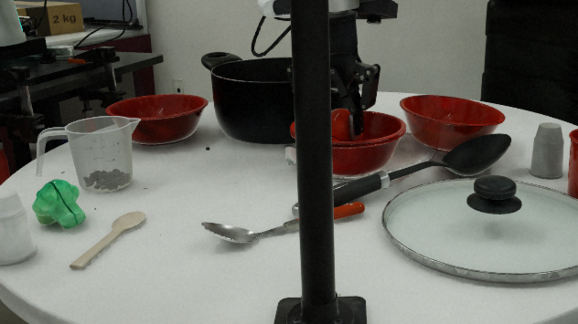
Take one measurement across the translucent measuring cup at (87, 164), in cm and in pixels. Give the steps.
Actual size ≈ 10.5 cm
Edges: (86, 191), (89, 117)
Size in pixels = sqrt((89 - 86)^2 + (191 - 117)^2) = 74 px
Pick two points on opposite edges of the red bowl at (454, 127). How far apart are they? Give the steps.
Actual size ≈ 13.4 cm
Edges: (405, 118), (494, 130)
Size in pixels = sqrt((494 - 405)^2 + (130 - 118)^2) = 90 px
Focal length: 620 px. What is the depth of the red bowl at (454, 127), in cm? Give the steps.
Depth = focal length * actual size / size in pixels = 620 * 13.4 / 90 = 92.3 cm
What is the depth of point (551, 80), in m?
1.298
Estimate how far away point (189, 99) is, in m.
1.085
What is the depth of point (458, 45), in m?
2.050
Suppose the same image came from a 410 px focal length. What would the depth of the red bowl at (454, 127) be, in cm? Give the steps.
Depth = focal length * actual size / size in pixels = 410 * 13.4 / 90 = 61.0 cm
